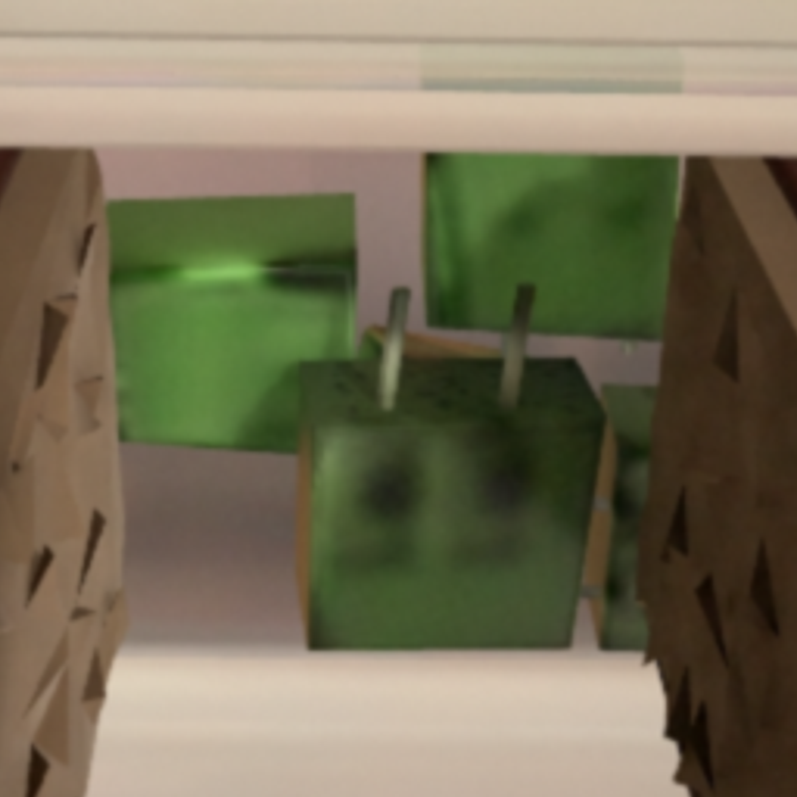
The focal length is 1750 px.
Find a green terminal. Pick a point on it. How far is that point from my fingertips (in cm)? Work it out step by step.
Where the fingertips would meet: pixel (384, 370), depth: about 7.3 cm
Green terminal: pixel (481, 502), depth: about 7.6 cm
Forward = object depth - fingertip depth = 7.6 - 7.3 = 0.3 cm
Right of the fingertips: about 0.4 cm
Down from the fingertips: about 0.6 cm
Distance = sqrt(forward^2 + right^2 + down^2) = sqrt(0.3^2 + 0.4^2 + 0.6^2) = 0.8 cm
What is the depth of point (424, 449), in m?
0.075
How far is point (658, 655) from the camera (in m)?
0.070
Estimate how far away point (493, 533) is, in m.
0.077
